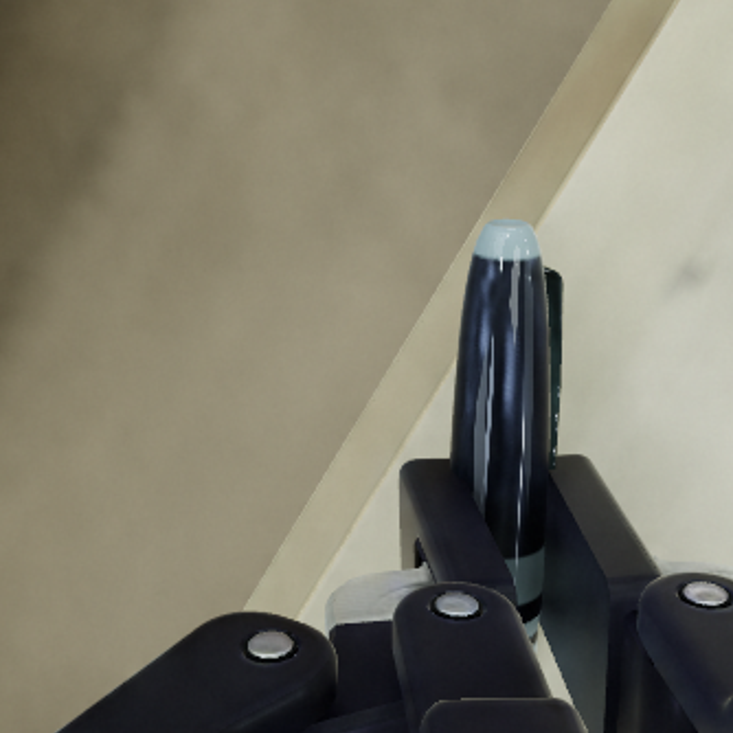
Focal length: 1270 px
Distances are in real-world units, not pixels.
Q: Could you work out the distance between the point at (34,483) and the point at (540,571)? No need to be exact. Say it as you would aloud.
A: twenty-four centimetres
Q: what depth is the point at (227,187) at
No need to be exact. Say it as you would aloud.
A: thirty-five centimetres
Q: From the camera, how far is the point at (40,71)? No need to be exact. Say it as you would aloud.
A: thirty-three centimetres
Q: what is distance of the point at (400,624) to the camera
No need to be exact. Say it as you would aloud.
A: twelve centimetres
